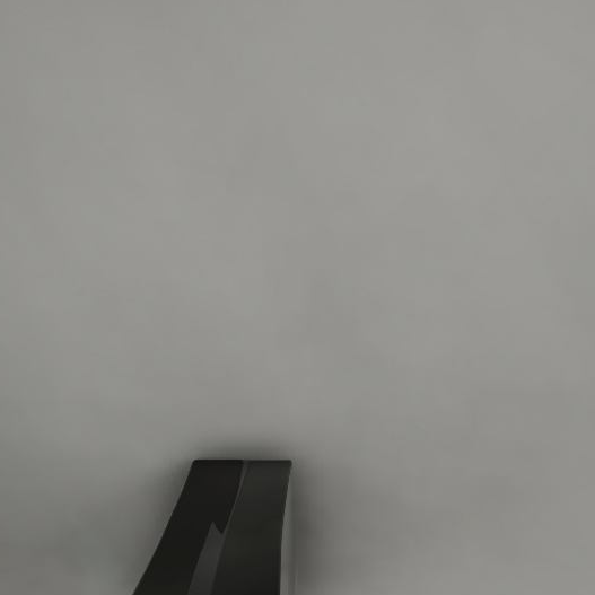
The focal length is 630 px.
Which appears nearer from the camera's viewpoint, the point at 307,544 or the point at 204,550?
the point at 204,550

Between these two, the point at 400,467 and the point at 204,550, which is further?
the point at 400,467

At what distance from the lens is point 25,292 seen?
0.203ft

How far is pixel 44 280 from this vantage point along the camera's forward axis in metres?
0.061

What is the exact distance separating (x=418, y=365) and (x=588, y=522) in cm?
3.2

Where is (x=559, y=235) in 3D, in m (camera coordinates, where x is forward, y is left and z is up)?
(0.061, -0.025, 0.006)

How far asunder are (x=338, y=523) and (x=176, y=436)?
2.2cm

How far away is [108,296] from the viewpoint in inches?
2.45

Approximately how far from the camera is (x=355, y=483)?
0.235 feet

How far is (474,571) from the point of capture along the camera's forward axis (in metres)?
0.078

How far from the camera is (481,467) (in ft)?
0.233

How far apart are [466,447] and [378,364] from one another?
0.015 m

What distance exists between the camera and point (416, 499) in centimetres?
7.3

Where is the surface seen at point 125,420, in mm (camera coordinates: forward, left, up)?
(68, 19, -13)

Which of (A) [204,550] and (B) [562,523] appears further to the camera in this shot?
(B) [562,523]

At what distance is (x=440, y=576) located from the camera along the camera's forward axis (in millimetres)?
78

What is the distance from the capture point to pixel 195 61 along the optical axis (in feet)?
0.178

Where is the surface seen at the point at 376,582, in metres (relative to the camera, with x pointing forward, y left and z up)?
(0.078, -0.010, -0.037)

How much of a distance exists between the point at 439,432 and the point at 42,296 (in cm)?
4.4
